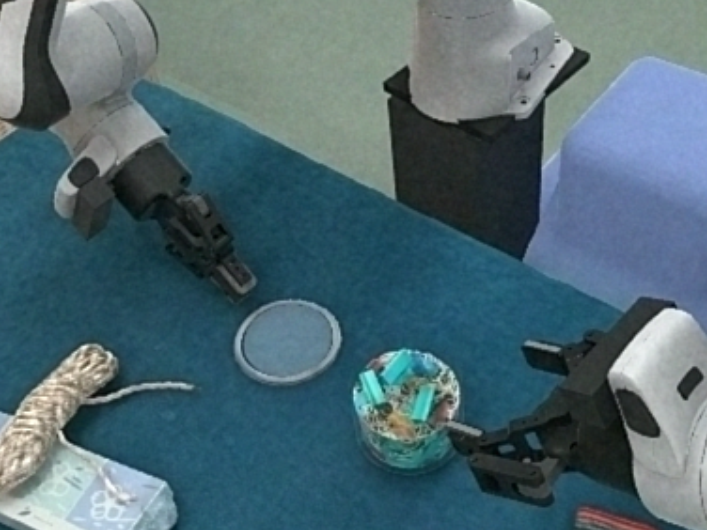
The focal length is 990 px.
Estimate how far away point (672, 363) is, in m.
0.566
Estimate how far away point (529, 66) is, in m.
1.207
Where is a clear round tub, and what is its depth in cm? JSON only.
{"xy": [388, 388], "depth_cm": 85.6}
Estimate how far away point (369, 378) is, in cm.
85.4
